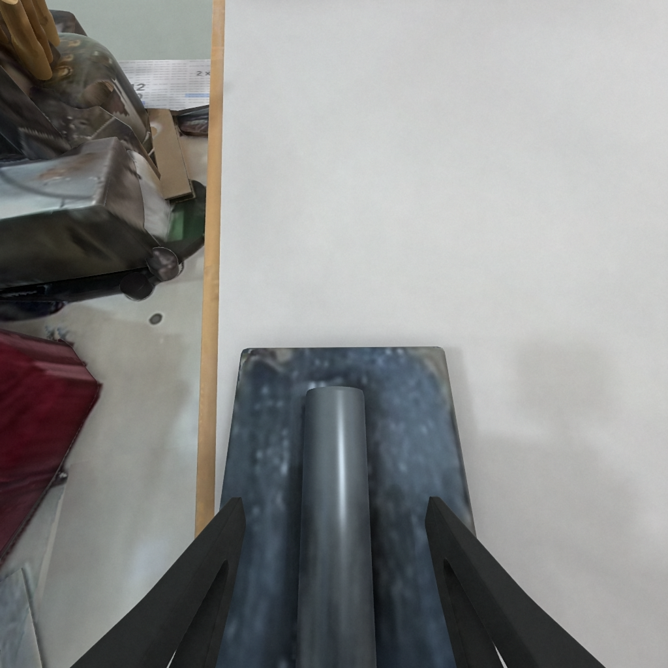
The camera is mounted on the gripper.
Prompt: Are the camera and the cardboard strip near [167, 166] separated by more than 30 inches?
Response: no

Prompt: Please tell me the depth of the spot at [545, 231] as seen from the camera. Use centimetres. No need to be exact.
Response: 21

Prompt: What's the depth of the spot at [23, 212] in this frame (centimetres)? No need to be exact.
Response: 23

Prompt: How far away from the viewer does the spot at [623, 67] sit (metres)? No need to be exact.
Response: 0.30

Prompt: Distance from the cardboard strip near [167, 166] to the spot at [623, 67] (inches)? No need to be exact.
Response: 22

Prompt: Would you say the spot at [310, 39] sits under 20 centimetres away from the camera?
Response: no

